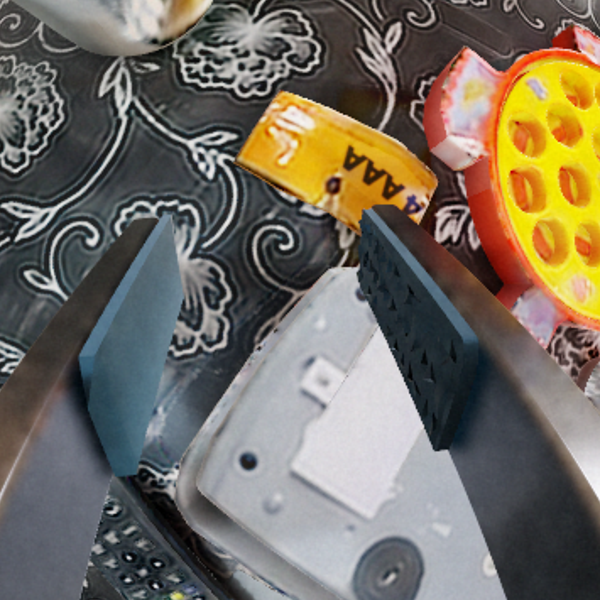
(1) How much farther forward along the gripper's pointing direction is the orange battery packet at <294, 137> than the fingertips?
a. 1.5cm
b. 10.1cm
c. 2.8cm
d. 5.3cm
Solution: b
(2) Want to know: pixel <201, 321> or pixel <587, 65>, nearer the gripper tips?
a. pixel <201, 321>
b. pixel <587, 65>
Solution: a
(3) How long is a straight line from the fingertips to pixel <291, 22>?
a. 15.6cm
b. 9.8cm
Solution: a
